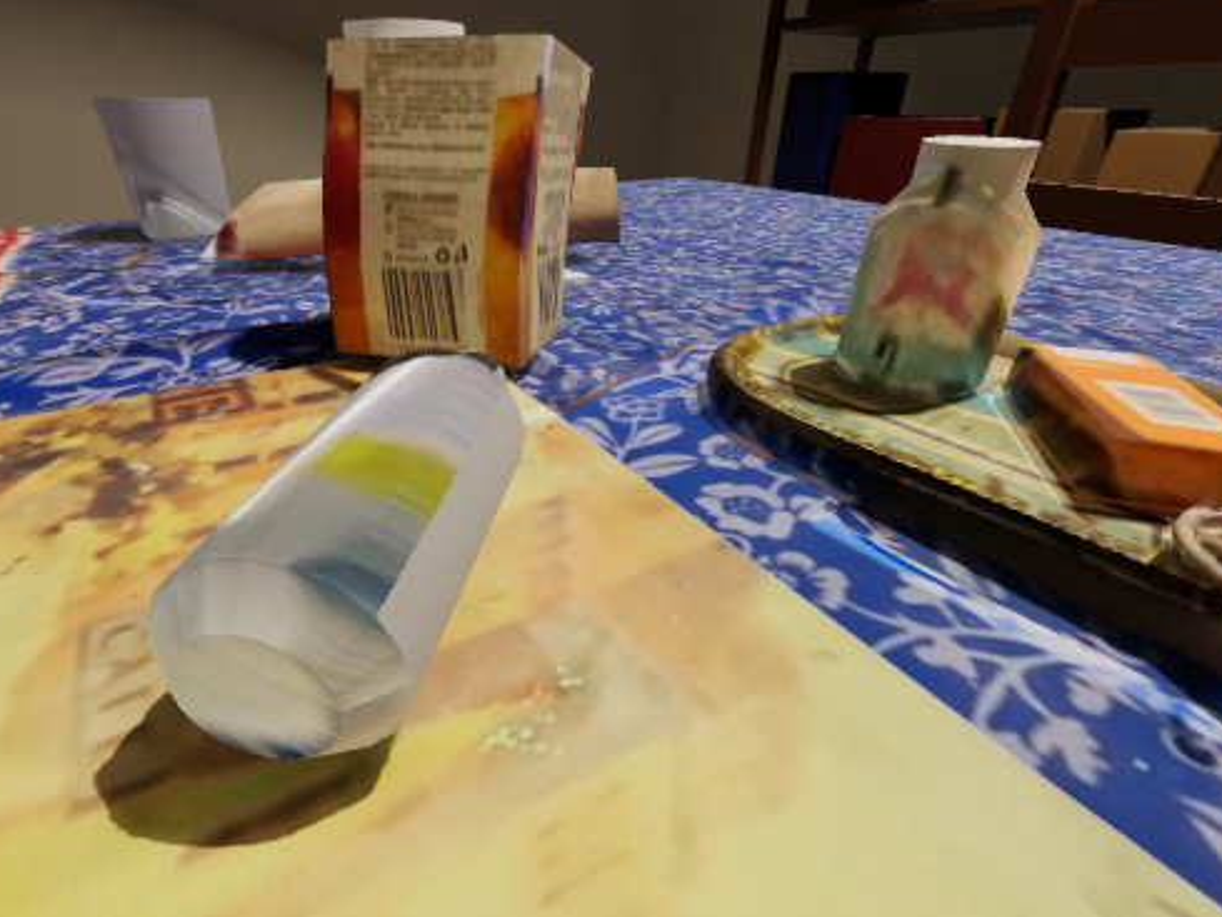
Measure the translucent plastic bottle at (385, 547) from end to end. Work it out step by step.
Physical size ≈ 8.0 cm
Edges: (204, 729), (522, 412)
Size in pixels = √((522 - 204)² + (729 - 412)²) = 449 px
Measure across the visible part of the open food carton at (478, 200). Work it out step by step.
Physical size ≈ 9.2 cm
Edges: (322, 195), (571, 203)
Size in pixels = √((571 - 322)² + (203 - 195)²) = 249 px
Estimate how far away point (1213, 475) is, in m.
0.134
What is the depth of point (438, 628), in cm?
9.2
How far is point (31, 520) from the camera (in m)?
0.148
